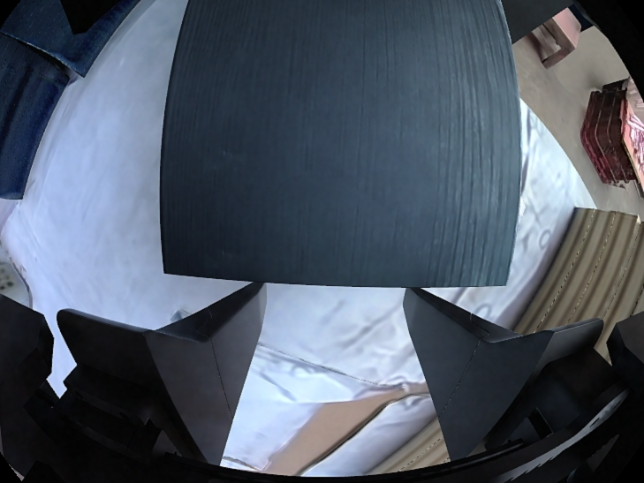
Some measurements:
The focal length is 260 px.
Prompt: What's the depth to the spot at (359, 52)? Measure in cm. A rough figure will do. Number only.
Response: 8

Prompt: Need to know the nearer one: the spot at (235, 38) or the spot at (290, 367).
Response: spot at (235, 38)

Prompt: If I'm looking through this camera, how far away is the spot at (196, 252)? Measure in cm. A rough figure will do. Number only.
Response: 10

Prompt: distance from camera to the spot at (218, 47)? Measure in cm. A rough figure will do. Number only.
Response: 8

Prompt: Checking: how far is the spot at (357, 254) from the spot at (473, 23)? Measure in cm. A rough figure will do. Number only.
Response: 12

Prompt: Give me the range from the camera to the spot at (473, 23). Measure in cm. A rough figure will do. Number only.
Response: 8

Prompt: Looking at this photo, what's the depth of the spot at (357, 254)? Measure in cm. A rough figure will do. Number only.
Response: 10

Prompt: Straight-line distance, the spot at (359, 52) to the spot at (290, 367)? Measure in cm. A rough figure will do. Number only.
Response: 21

